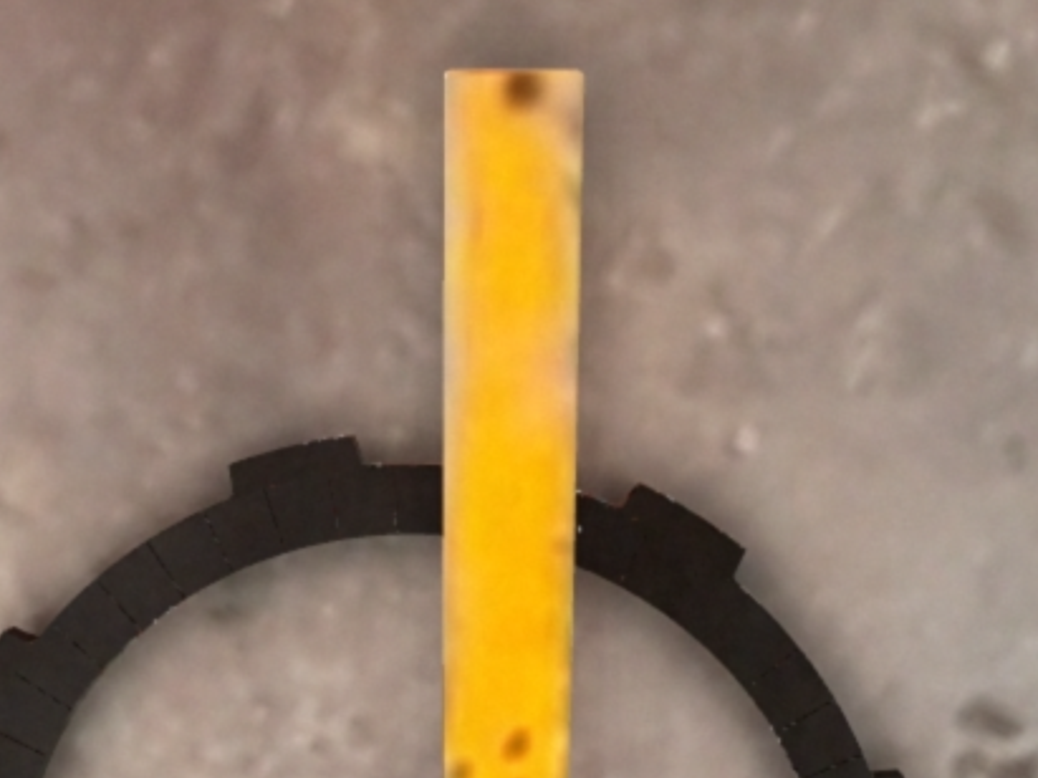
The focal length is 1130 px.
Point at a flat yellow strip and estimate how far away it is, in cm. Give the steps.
Position in the image: (521, 695)
Edges: (442, 714), (570, 715)
Apparent size = √((570 - 442)² + (715 - 714)²) = 128 px
True size ≈ 1.1 cm
Distance = focal length · true size / apparent size = 1130 · 1.1 / 128 = 9.7 cm
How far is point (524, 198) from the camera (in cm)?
9.4
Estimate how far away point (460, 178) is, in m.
0.094
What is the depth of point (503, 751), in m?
0.100
